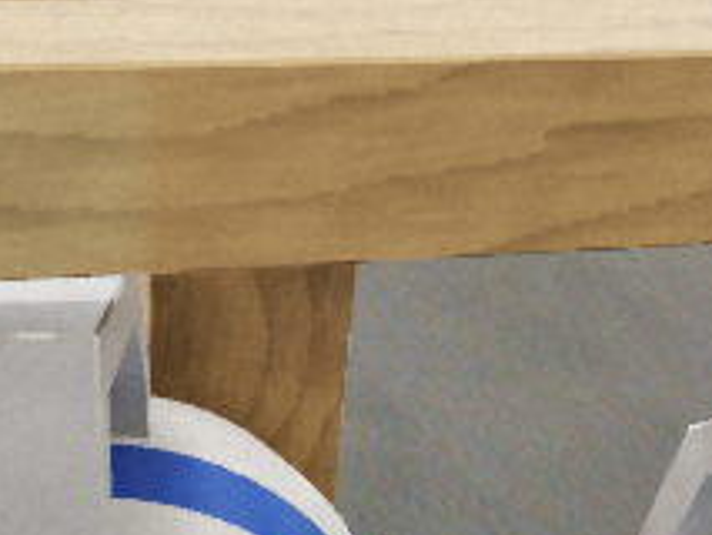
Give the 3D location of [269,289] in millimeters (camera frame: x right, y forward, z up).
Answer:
(-9, 129, -2)

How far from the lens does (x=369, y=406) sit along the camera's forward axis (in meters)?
0.500

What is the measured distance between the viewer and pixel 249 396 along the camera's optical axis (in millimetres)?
134

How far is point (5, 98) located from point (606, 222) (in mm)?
35

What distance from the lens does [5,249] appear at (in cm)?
6.5

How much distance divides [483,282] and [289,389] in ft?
1.591

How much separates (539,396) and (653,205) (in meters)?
0.451

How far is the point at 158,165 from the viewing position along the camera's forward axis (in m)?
0.066

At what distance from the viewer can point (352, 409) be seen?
497mm

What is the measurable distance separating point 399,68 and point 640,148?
1.6cm

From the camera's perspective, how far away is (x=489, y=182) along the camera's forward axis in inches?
2.83

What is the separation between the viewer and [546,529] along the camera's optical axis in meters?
0.436

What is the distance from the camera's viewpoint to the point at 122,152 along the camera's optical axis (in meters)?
0.065

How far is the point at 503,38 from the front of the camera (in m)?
0.072

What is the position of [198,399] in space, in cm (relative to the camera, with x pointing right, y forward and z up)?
(-1.7, 13.2, -1.4)

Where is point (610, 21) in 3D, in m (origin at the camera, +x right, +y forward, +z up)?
(0.015, 0.077, 0.015)
